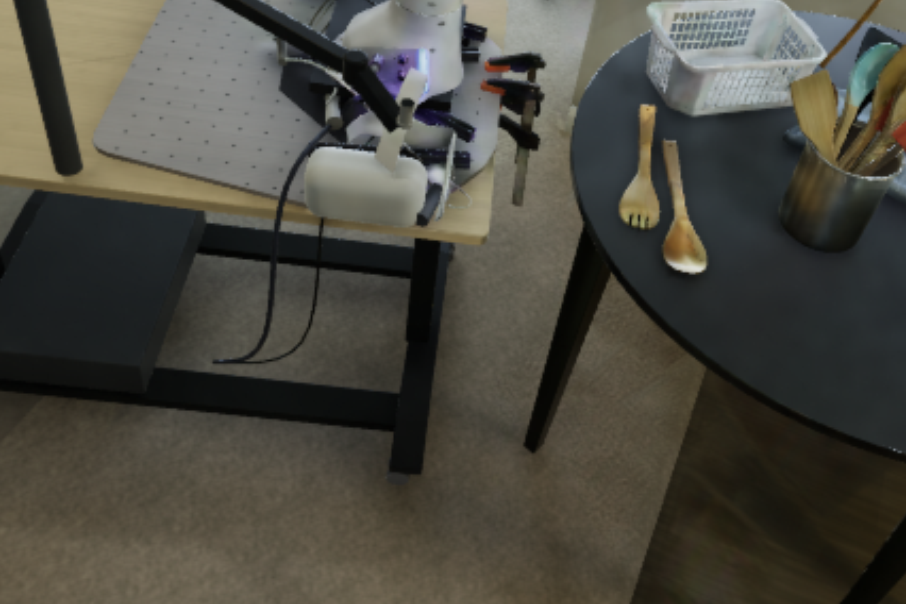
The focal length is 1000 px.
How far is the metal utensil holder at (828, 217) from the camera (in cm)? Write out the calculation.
Physical size ≈ 12.9 cm
Edge pixels: (793, 173), (876, 208)
Apparent size = √((876 − 793)² + (208 − 173)²) = 90 px
Depth = focal length × physical size / apparent size = 1000 × 12.9 / 90 = 143.3 cm
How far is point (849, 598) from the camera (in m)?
1.645
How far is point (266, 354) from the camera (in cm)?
214.6
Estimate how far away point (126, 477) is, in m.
1.897
